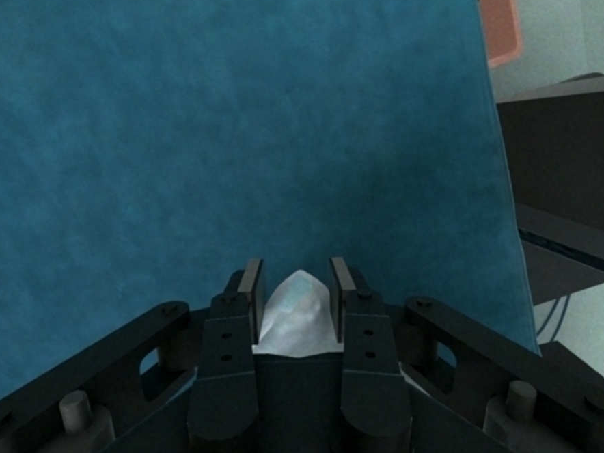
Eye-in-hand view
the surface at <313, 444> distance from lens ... 62 mm
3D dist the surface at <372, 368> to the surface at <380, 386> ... 9 mm
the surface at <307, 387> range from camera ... 75 mm
